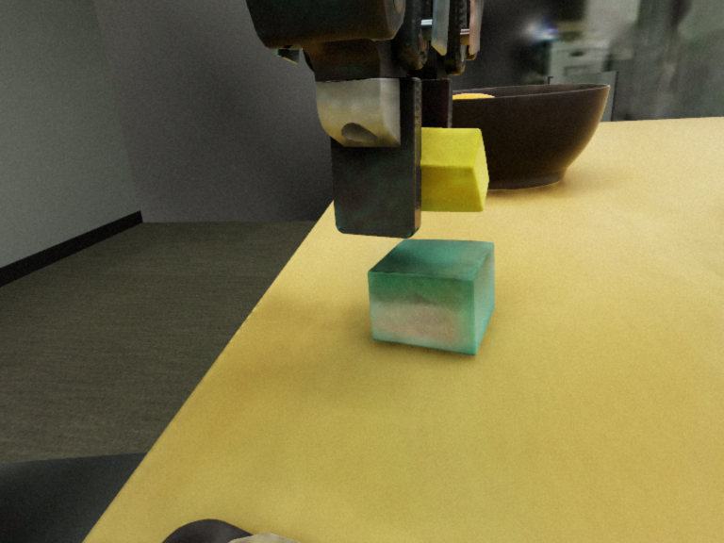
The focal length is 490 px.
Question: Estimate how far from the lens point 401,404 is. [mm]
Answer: About 126 mm.

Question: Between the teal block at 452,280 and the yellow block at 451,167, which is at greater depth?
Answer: The teal block.

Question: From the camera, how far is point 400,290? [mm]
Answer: About 147 mm.

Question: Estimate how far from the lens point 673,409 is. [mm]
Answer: About 118 mm.

